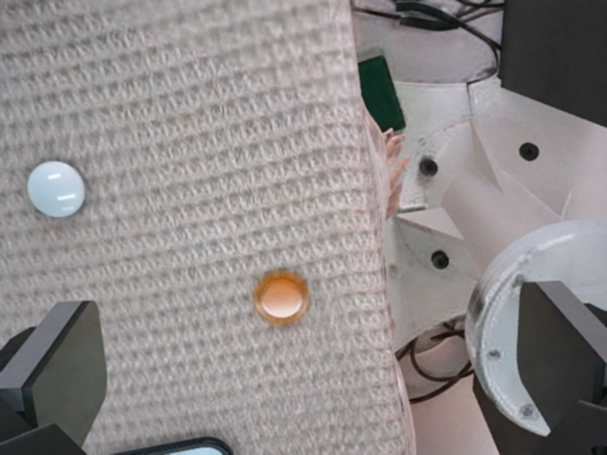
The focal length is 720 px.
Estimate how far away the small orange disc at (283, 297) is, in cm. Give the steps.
Actual span ≈ 3.0 cm
Edges: (253, 297), (310, 297)
Apparent span = 310 - 253 = 57 px
Depth = focal length × actual span / apparent span = 720 × 3.0 / 57 = 37.9 cm
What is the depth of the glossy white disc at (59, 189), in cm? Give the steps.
Actual span ≈ 2.9 cm
Edges: (27, 189), (85, 189)
Apparent span = 85 - 27 = 58 px
Depth = focal length × actual span / apparent span = 720 × 2.9 / 58 = 36.0 cm
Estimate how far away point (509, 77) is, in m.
0.991
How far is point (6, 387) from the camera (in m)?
0.109
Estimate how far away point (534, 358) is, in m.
0.138
